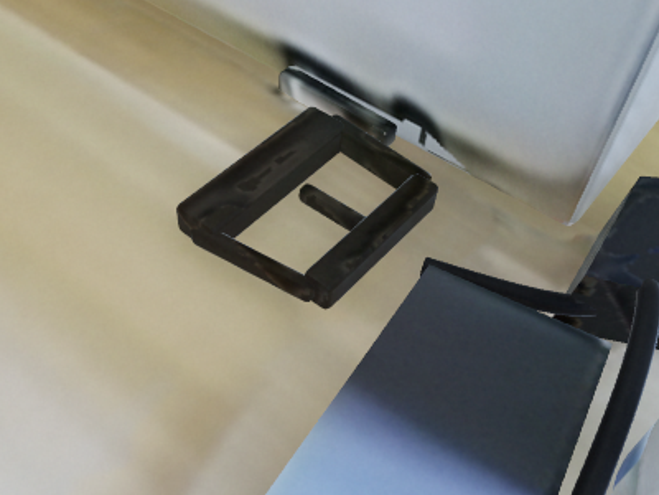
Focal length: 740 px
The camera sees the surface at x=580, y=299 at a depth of 0.22 meters.
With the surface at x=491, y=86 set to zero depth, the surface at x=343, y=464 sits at -0.08 meters.
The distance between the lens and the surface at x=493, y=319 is 0.20 meters.
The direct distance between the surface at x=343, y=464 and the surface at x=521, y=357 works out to 0.06 meters.
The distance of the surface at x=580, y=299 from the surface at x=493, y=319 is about 0.04 meters.
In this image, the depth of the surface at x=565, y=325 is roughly 0.20 meters.
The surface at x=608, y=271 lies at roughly 0.21 meters from the camera.
